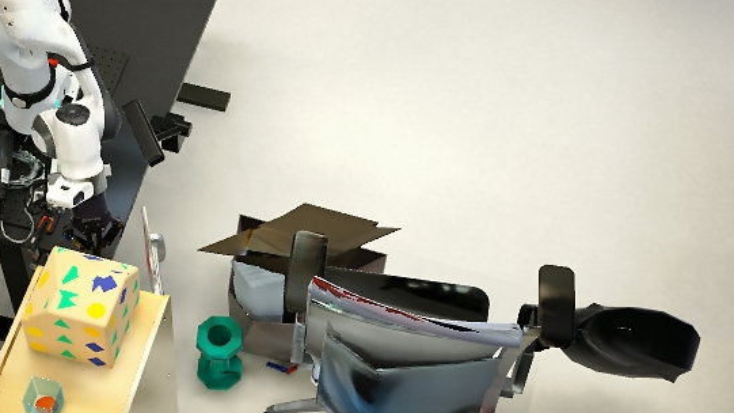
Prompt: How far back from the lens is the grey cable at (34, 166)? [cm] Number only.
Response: 296

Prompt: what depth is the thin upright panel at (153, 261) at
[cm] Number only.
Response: 254

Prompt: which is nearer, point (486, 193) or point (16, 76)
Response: point (16, 76)

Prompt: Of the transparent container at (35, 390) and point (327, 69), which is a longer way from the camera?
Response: point (327, 69)

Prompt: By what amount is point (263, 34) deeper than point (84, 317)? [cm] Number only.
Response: 205

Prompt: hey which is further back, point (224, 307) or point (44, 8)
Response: point (224, 307)

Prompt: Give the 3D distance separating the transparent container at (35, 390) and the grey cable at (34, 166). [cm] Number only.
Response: 82

